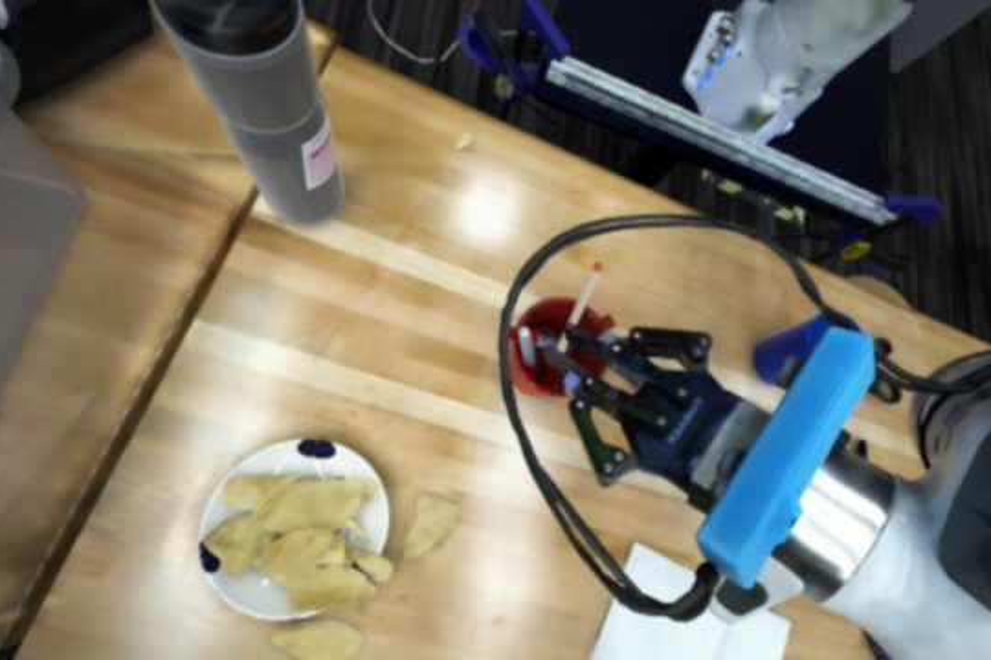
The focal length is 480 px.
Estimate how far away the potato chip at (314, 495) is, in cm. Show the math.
True size ≈ 4.0 cm
Endpoints: (314, 478), (316, 527)
Apparent size = √((316 - 314)² + (527 - 478)²) = 49 px
Depth = focal length · true size / apparent size = 480 · 4.0 / 49 = 39.2 cm
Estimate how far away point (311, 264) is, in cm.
45.7
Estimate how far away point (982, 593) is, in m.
0.217
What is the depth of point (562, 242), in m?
0.284
